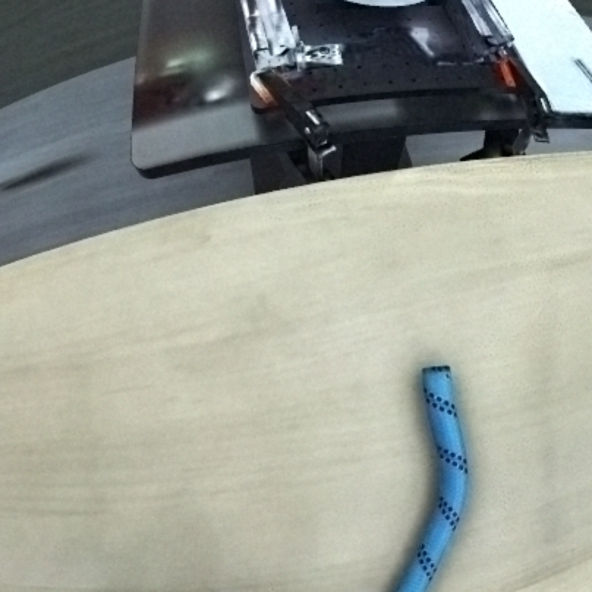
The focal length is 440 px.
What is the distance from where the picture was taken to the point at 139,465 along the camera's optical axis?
20.0 cm

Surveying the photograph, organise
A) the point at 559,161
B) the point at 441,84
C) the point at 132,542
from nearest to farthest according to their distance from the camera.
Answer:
the point at 132,542 → the point at 559,161 → the point at 441,84

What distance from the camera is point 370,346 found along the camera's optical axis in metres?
0.21

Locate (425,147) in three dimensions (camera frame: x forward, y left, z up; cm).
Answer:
(121.2, -37.5, 43.8)

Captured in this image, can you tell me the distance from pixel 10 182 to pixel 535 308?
62.48 inches

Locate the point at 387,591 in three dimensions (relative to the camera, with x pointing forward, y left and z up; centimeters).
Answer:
(17.7, -4.4, -14.2)

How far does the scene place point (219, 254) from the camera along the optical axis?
0.23m

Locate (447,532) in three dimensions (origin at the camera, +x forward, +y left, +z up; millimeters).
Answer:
(172, -69, -106)

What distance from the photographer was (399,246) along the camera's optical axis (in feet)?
0.73

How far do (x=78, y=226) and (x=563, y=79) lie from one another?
4.079ft

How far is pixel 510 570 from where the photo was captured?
0.17m

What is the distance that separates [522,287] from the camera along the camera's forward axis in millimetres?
214

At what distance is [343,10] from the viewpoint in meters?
0.44

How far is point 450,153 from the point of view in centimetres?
120.3

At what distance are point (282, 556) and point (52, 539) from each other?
0.419 ft

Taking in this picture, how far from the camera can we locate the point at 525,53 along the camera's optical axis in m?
0.42

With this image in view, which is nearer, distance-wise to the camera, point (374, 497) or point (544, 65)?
point (374, 497)

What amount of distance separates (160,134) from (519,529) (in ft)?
1.45

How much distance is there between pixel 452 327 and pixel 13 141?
1.68m

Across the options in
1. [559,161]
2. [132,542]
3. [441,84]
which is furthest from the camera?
[441,84]

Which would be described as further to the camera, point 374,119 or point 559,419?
point 374,119

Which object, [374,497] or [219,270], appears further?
[219,270]

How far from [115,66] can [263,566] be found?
1.67m
